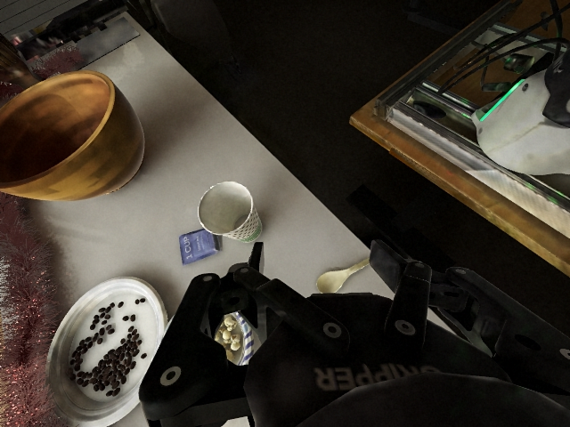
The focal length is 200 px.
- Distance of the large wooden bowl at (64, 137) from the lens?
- 19.8 inches
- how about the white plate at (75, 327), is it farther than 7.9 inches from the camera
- yes
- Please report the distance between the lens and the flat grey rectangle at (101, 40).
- 30.5 inches
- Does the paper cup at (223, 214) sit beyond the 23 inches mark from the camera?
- no
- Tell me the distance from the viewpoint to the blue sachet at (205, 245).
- 15.6 inches
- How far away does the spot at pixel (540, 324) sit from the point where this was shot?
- 2.9 inches
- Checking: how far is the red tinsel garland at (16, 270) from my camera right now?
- 15.9 inches
